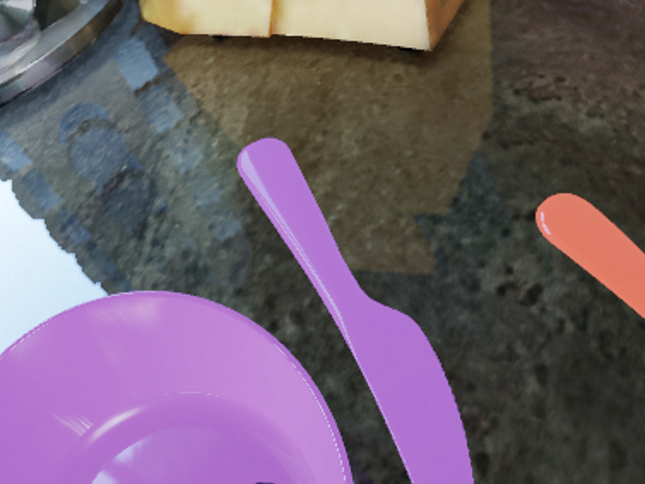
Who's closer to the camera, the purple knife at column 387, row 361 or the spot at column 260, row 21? purple knife at column 387, row 361
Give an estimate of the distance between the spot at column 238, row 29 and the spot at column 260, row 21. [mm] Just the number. 18
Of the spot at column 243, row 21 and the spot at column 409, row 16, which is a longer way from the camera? spot at column 243, row 21
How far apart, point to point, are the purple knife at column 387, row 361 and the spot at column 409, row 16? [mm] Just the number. 156
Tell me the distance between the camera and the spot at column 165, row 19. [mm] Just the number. 301
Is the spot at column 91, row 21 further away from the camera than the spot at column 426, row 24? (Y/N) Y
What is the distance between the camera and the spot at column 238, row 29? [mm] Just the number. 284
